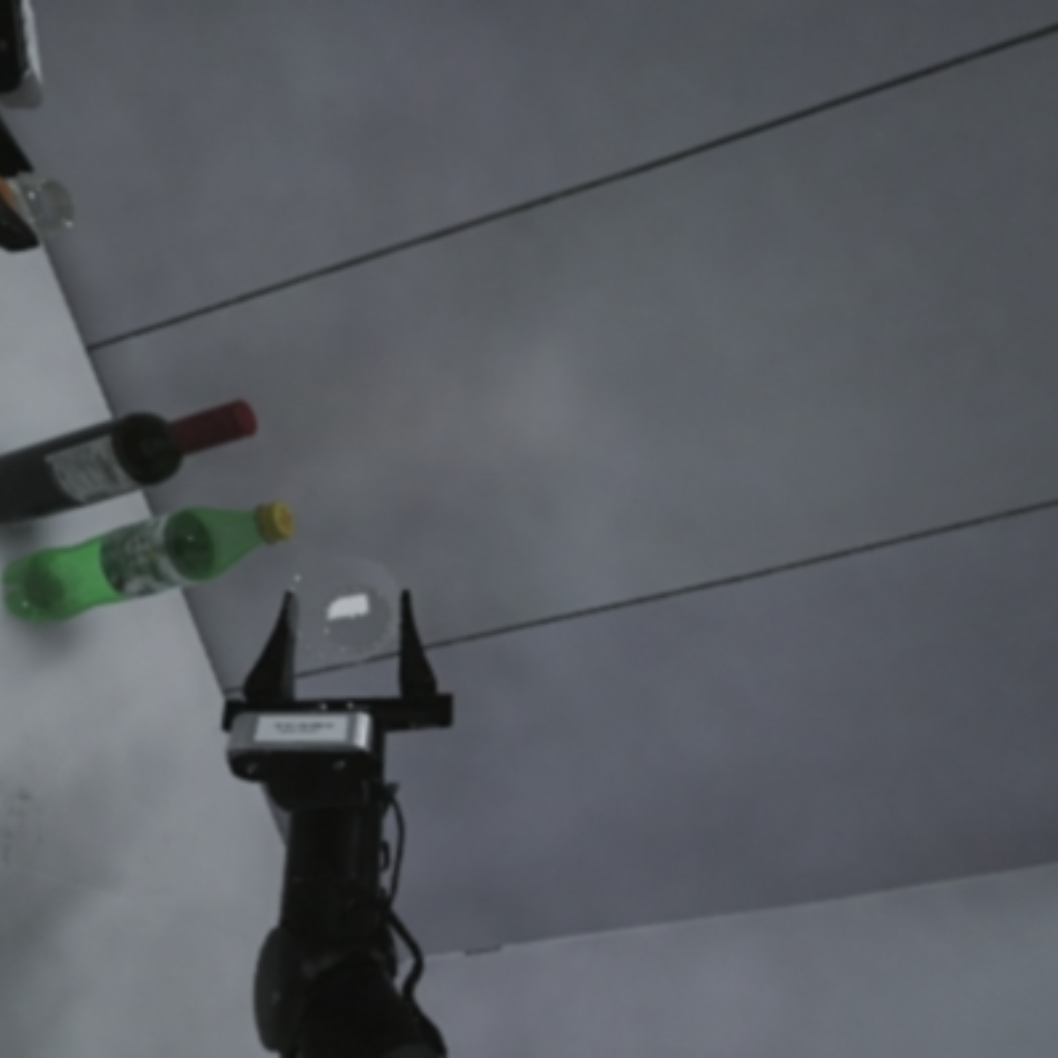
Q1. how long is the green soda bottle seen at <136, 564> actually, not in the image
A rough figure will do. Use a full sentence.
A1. Measured end to end, the green soda bottle seen at <136, 564> is approximately 9 inches.

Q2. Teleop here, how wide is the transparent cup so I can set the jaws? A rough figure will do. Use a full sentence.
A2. The width of the transparent cup is 3 inches.

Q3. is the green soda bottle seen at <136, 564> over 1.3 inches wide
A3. Yes

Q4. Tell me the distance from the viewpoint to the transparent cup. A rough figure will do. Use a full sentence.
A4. In camera coordinates, the transparent cup has a depth of 22 inches.

